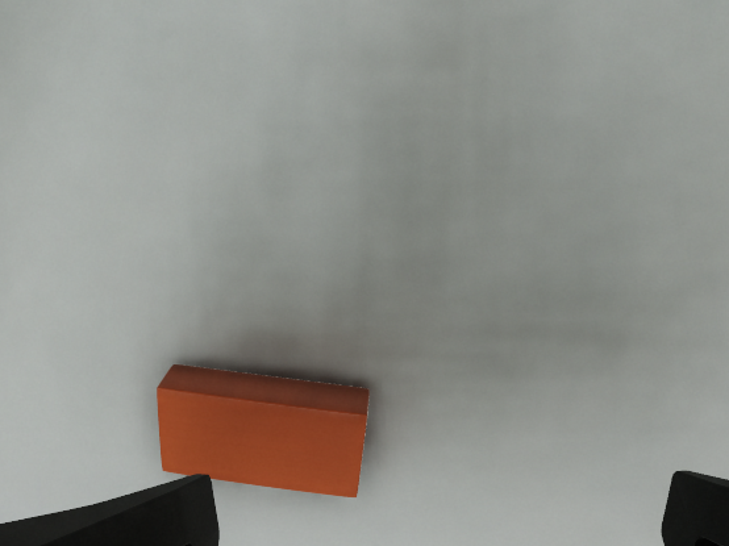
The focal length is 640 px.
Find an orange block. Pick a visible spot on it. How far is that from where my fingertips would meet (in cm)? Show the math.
Where the fingertips would meet: at (446, 507), depth ≈ 11.5 cm
Orange block: at (241, 425), depth ≈ 17.0 cm
Forward = object depth - fingertip depth = 17.0 - 11.5 = 5.5 cm
Right of the fingertips ≈ -5.2 cm
Down from the fingertips ≈ -1.0 cm
Total distance = √(forward² + right² + down²) = √(5.5² + (-5.2)² + (-1.0)²) = 7.6 cm
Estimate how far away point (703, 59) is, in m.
0.14
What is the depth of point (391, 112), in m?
0.15
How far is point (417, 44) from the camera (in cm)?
14.1
